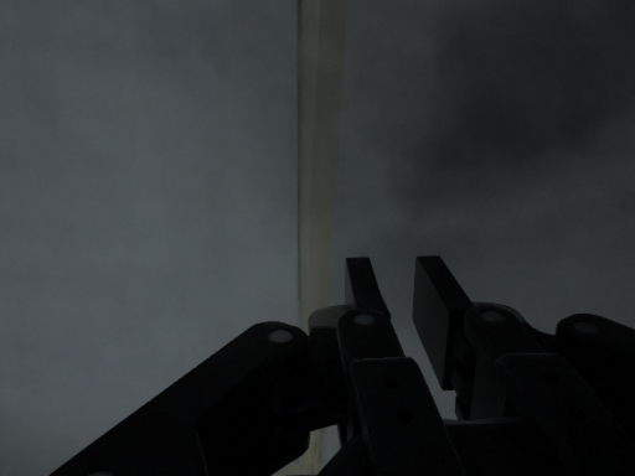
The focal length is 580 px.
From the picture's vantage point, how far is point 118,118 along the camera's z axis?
188mm

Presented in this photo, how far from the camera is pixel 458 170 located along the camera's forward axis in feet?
0.665

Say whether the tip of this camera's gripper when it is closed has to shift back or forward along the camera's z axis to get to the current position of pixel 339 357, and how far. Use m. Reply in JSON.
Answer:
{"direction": "back", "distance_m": 0.050}

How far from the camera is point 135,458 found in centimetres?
8.5

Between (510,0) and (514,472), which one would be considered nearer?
(514,472)

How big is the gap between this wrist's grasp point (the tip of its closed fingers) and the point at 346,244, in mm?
45

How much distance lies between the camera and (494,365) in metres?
0.108

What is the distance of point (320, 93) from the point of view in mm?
195

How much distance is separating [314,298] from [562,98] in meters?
0.112

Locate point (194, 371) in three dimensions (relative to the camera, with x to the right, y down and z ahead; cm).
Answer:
(-2.3, 2.4, 10.6)

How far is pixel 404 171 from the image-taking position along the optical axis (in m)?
0.203

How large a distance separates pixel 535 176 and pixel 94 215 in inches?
6.02

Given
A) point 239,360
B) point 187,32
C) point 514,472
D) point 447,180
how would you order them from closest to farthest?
point 514,472
point 239,360
point 187,32
point 447,180

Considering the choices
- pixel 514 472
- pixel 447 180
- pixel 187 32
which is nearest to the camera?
pixel 514 472

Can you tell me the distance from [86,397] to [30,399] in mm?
20

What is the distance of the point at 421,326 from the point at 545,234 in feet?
0.251

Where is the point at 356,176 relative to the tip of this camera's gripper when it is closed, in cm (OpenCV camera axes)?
(-0.8, -3.6, 3.3)

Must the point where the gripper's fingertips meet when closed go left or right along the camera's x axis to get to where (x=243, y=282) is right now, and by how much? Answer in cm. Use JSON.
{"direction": "left", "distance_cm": 4.9}

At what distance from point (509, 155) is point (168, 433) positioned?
0.506 ft

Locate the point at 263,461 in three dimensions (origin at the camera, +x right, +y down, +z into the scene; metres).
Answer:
(-0.011, 0.045, 0.116)

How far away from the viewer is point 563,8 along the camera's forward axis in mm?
185

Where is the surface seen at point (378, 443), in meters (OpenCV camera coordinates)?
(0.009, 0.029, 0.081)

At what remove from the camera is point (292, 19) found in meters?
0.184

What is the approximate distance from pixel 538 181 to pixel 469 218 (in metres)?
0.027

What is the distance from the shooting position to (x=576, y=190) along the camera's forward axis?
0.206 m

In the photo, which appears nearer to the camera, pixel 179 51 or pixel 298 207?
pixel 179 51
